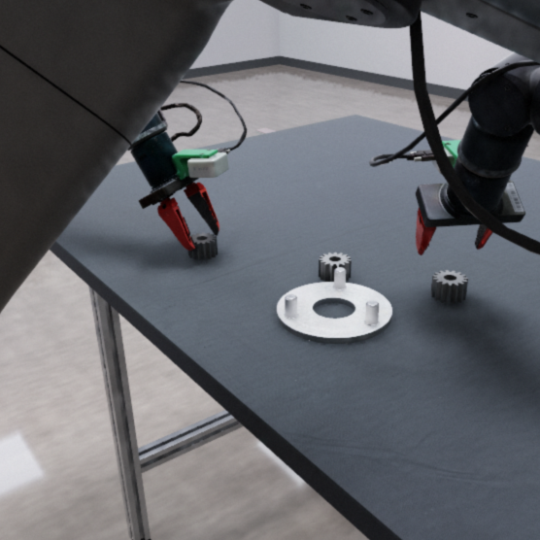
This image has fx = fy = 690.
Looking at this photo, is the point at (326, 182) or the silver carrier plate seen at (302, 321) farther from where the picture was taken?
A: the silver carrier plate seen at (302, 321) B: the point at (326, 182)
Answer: B
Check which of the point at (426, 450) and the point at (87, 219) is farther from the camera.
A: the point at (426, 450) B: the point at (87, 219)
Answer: B
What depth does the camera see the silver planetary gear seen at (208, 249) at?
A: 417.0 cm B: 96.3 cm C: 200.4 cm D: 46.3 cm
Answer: B
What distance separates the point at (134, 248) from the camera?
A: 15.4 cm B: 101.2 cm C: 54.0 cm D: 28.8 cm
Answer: B
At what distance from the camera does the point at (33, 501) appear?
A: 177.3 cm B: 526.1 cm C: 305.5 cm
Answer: A
